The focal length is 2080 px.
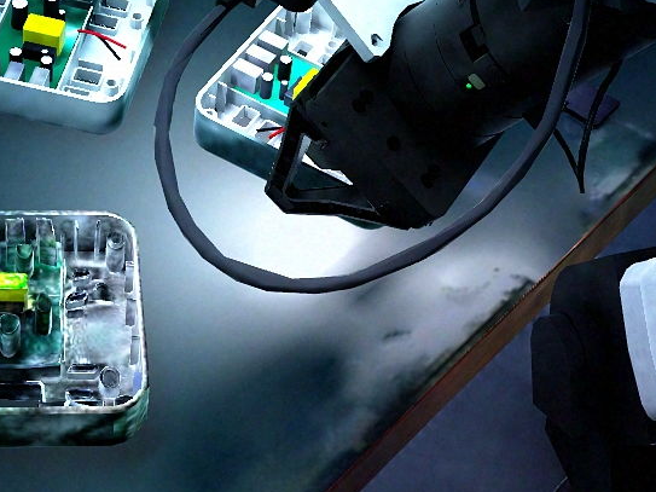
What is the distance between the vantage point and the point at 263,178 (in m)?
0.89

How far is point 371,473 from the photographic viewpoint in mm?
820

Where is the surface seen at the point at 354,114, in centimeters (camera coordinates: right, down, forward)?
(1.0, -4.8, 76.1)

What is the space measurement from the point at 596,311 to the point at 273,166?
0.20 metres

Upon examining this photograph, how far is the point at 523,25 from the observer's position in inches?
28.30

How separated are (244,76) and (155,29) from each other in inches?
2.04

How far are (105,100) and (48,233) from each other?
78 millimetres

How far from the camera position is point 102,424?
2.553 ft

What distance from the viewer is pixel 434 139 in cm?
77.6

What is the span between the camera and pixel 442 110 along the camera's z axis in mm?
762

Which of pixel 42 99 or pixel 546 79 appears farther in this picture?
pixel 42 99

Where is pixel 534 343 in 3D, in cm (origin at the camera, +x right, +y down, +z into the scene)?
(7.0, 3.3, 70.5)

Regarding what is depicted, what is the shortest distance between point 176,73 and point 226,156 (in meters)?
0.16

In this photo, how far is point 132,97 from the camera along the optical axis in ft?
2.98

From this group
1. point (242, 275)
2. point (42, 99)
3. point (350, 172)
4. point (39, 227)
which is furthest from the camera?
point (42, 99)

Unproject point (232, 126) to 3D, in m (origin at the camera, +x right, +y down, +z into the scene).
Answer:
(-0.040, -0.051, 0.879)

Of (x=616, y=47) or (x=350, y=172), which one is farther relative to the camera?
(x=350, y=172)

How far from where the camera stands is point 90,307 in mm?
832

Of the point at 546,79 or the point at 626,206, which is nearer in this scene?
the point at 546,79

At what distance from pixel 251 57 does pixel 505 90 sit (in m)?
0.20

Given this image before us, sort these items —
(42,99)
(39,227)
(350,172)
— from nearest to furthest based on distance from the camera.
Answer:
(350,172) → (39,227) → (42,99)

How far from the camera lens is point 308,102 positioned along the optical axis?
30.11 inches

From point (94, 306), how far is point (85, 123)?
3.81 inches
